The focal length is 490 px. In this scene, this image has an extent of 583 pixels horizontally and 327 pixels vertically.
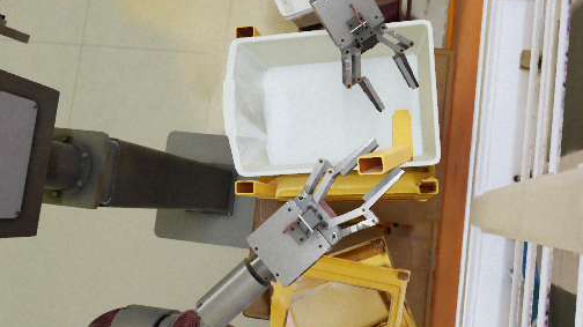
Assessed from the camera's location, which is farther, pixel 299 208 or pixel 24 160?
pixel 24 160

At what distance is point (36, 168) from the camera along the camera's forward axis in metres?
0.92

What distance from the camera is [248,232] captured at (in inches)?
72.75

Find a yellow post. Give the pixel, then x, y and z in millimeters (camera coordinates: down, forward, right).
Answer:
(381, 164), at (2, 651, 122)

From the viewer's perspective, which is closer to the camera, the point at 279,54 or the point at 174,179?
the point at 279,54

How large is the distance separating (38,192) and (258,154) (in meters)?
0.41

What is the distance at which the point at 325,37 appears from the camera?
0.81m

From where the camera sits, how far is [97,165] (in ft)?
3.57

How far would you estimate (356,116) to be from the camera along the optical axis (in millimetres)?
909

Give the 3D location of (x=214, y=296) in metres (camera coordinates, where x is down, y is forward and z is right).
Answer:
(0.172, 0.639, -0.098)

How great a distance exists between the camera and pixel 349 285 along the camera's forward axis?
136.5 centimetres

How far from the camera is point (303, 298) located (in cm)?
139.2

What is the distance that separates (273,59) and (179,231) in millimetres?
1167

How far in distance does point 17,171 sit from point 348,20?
0.61 meters

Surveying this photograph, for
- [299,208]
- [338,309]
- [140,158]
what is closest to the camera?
[299,208]

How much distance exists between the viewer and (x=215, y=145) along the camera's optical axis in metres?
1.92

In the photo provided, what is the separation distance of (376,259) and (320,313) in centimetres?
22.7

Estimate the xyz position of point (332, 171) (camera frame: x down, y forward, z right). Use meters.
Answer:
(0.010, 0.620, 0.053)
